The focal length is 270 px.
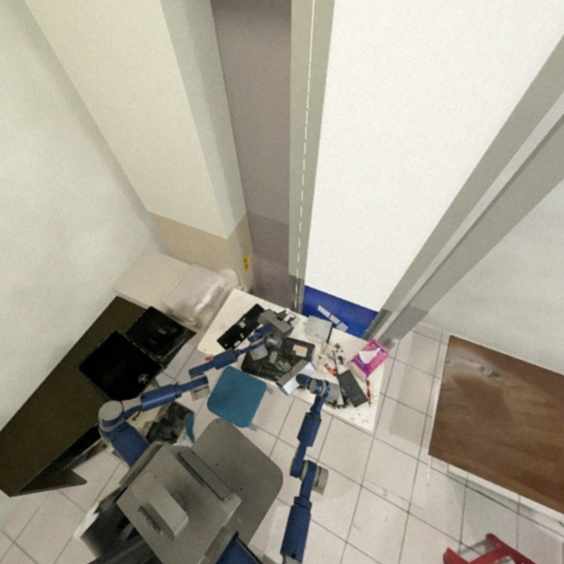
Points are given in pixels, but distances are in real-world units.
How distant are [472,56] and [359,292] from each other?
2.670 ft

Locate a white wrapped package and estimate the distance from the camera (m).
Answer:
[205, 282], 1.706 m

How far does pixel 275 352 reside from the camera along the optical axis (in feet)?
4.431

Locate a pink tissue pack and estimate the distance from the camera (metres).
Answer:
(372, 360), 1.258 metres

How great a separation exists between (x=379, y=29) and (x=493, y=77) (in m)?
0.210

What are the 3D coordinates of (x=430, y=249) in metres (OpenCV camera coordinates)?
(0.433, -0.095, 0.807)

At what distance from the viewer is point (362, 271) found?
1.031 metres

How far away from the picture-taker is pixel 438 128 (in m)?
0.560

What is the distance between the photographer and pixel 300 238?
101.5 cm

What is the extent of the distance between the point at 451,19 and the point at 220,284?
1488 mm

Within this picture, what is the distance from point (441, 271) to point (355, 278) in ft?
0.960

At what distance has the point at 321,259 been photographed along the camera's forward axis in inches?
42.49

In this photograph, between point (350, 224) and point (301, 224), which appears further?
point (301, 224)

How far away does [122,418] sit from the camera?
0.953 meters

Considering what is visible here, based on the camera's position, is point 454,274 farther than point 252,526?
No

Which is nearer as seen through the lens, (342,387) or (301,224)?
(301,224)

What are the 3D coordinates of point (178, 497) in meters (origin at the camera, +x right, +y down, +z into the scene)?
(-0.298, 0.618, 0.793)

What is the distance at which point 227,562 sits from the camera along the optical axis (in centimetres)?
76.3

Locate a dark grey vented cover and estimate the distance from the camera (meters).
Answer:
(360, 396), 1.256 meters

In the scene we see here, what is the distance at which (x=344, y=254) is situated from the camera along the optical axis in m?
0.996
